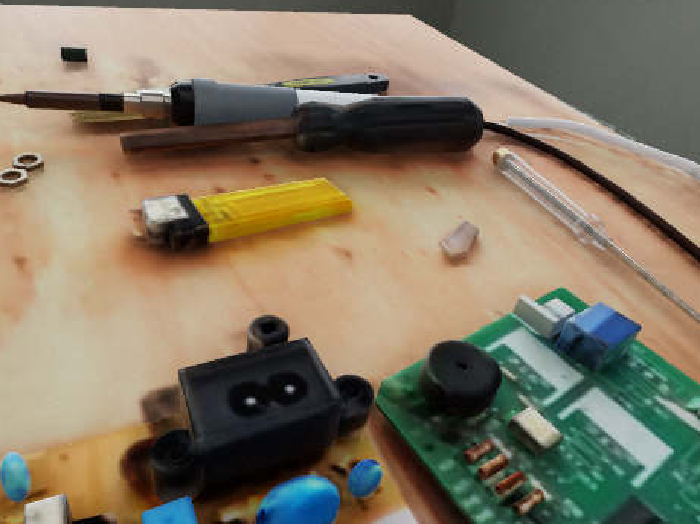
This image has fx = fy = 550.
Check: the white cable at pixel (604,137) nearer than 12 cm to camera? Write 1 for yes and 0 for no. 0
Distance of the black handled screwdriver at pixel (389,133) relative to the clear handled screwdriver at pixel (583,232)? Approximately 9.2 cm.
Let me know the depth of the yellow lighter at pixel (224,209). Its depth is about 19.5 cm.
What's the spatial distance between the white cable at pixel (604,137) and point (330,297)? I get 20.2 cm.
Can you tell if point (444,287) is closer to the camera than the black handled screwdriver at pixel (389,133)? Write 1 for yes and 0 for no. 1
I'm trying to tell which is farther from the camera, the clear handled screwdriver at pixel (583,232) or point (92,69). The more distant is point (92,69).
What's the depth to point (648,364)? About 16.0 cm.
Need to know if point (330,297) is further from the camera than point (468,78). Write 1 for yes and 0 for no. 0
